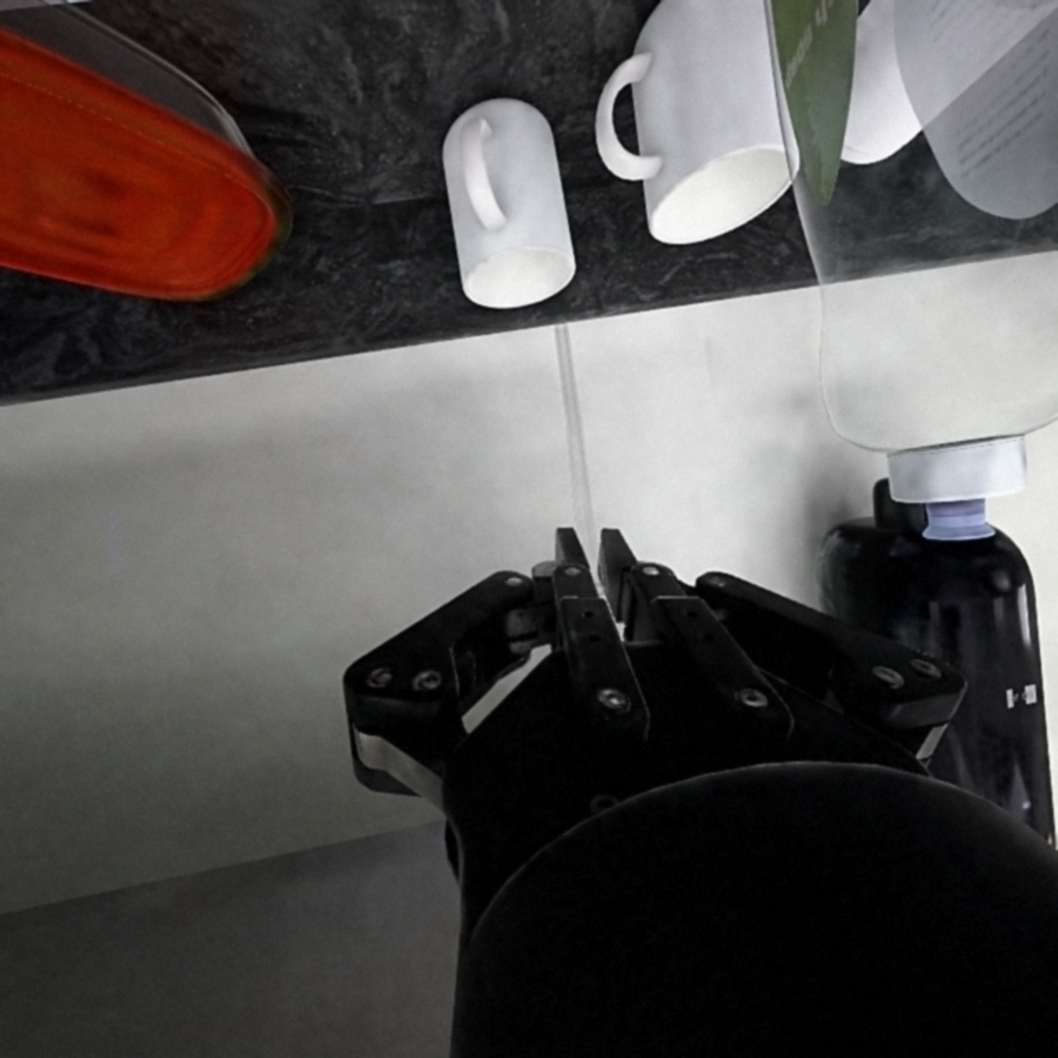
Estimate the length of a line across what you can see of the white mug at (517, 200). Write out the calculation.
Real span ~ 7.3 cm
Edges: (451, 212), (563, 193)
Span in the image = sqrt((563 - 451)**2 + (212 - 193)**2) = 114 px
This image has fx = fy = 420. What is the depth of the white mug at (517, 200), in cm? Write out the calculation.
Depth = focal length * real span / span in the image = 420 * 7.3 / 114 = 26.9 cm
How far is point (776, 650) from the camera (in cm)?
11.1
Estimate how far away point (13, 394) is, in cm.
31.1
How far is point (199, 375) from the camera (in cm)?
33.0
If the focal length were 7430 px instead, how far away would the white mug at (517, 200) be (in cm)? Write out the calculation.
Depth = focal length * real span / span in the image = 7430 * 7.3 / 114 = 475.8 cm
